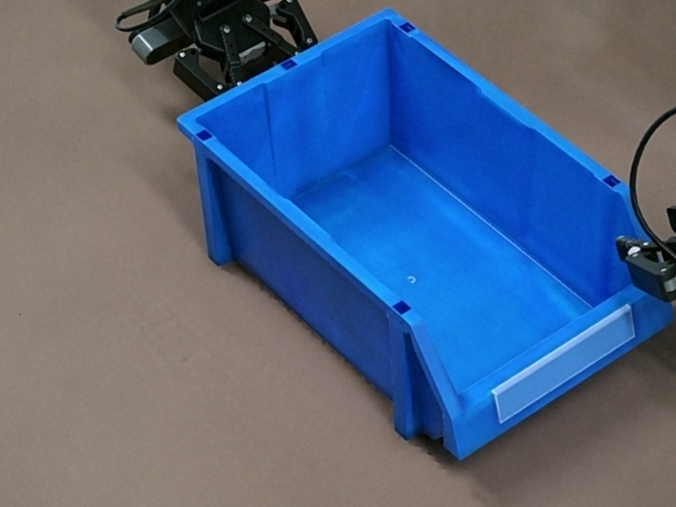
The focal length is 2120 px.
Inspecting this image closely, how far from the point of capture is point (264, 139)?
6.446 ft

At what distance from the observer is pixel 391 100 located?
2042 millimetres

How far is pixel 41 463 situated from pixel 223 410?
0.532 ft

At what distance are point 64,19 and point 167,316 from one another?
0.461m

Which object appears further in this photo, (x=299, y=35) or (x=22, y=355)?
(x=299, y=35)

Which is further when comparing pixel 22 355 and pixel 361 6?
pixel 361 6

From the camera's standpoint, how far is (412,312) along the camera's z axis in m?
1.711

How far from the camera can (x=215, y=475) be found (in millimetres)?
1799

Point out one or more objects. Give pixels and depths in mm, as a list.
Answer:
- blue plastic bin [427,228]: 1993 mm

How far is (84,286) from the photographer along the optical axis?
6.457 ft

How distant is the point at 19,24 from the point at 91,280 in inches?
15.80

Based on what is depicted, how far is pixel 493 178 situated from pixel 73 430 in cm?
44.7

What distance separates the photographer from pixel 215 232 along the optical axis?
1947mm

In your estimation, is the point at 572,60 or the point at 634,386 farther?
the point at 572,60

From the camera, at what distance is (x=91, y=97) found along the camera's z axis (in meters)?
2.161

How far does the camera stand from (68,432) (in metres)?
1.842

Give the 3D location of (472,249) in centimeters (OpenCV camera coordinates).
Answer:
(12.5, -0.4, 197.0)

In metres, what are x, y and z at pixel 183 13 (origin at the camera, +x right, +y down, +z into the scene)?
(-0.145, -0.226, 2.003)
